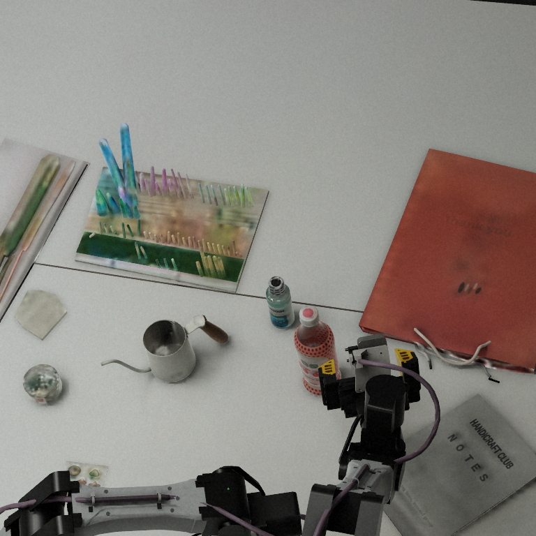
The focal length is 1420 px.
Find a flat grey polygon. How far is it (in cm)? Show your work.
Location: (33, 318)
Opposite edges: (23, 328), (54, 293)
Size in pixels = sqrt((54 - 23)^2 + (328 - 293)^2) = 47 px
Actual size: about 8.3 cm
Depth = focal length * actual size / size in pixels = 1420 * 8.3 / 47 = 250.8 cm
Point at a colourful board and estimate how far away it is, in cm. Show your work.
Location: (194, 246)
Opposite edges: (95, 191), (258, 224)
Size in pixels = sqrt((258 - 95)^2 + (224 - 191)^2) = 166 px
Actual size: about 29.7 cm
Depth = focal length * actual size / size in pixels = 1420 * 29.7 / 166 = 254.1 cm
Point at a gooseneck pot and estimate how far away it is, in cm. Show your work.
Location: (169, 362)
Opposite edges: (147, 327), (185, 377)
Size in pixels = sqrt((185 - 147)^2 + (377 - 327)^2) = 63 px
Actual size: about 10.7 cm
Depth = focal length * actual size / size in pixels = 1420 * 10.7 / 63 = 241.2 cm
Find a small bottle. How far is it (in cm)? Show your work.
Location: (279, 315)
Opposite edges: (268, 309), (292, 305)
Size in pixels = sqrt((292 - 268)^2 + (309 - 305)^2) = 24 px
Actual size: about 4.0 cm
Depth = focal length * actual size / size in pixels = 1420 * 4.0 / 24 = 236.7 cm
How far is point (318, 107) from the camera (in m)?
2.662
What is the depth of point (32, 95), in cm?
275.4
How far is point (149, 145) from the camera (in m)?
2.655
